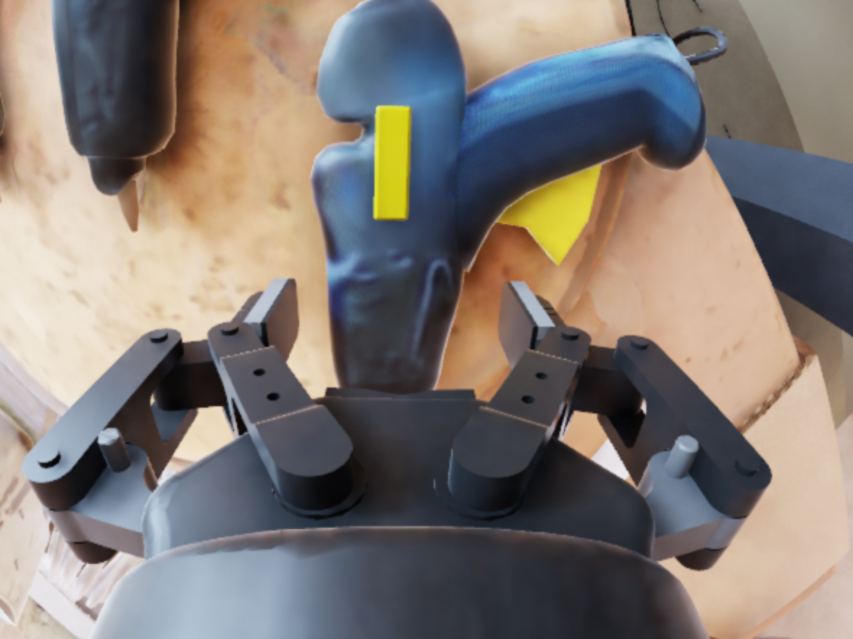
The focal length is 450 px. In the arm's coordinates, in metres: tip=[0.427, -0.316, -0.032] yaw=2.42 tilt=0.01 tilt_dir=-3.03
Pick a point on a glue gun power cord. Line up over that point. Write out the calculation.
Glue gun power cord: pixel (694, 32)
Going straight down, the gripper lands at: (398, 285)
Gap right in the picture ≈ 0.143 m
Gap up in the picture ≈ 0.119 m
Picture right, in the arm's axes = (cos(yaw), sin(yaw)) = (cos(2.42), sin(2.42)) = (-0.751, 0.661)
Picture up, in the arm's axes = (-sin(yaw), cos(yaw)) = (-0.661, -0.751)
Move = gap right × picture right + gap up × picture up = 0.143 × (-0.751, 0.661) + 0.119 × (-0.661, -0.751) = (-0.186, 0.005) m
New position = tip + move = (0.427, -0.316) + (-0.186, 0.005) = (0.241, -0.311) m
Distance to move = √((-0.186)² + 0.005²) = 0.186 m
Lined up to begin with (within 0.02 m)? 0.186 ≥ 0.02, so no
